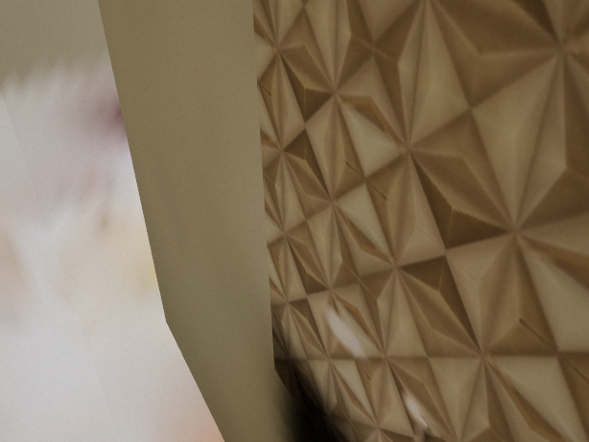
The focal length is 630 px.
Which is at less depth: the spot at pixel [184, 329] or the spot at pixel [183, 121]?
The spot at pixel [183, 121].

Depth-wise, the spot at pixel [168, 300] or the spot at pixel [264, 270]: which comes first?
The spot at pixel [264, 270].

Is the spot at pixel [162, 141] at a shallower depth than the spot at pixel [291, 422]? Reply YES or NO.
NO.

Estimate the distance that separates the spot at pixel [183, 121] and the spot at pixel [162, 141].
~195 millimeters.

For the log: distance between the spot at pixel [291, 422] and the spot at pixel [184, 329]?
~718 millimeters.

Tell me how far into the scene the spot at pixel [166, 307] sits, measured from the camera.
~1751 millimeters.

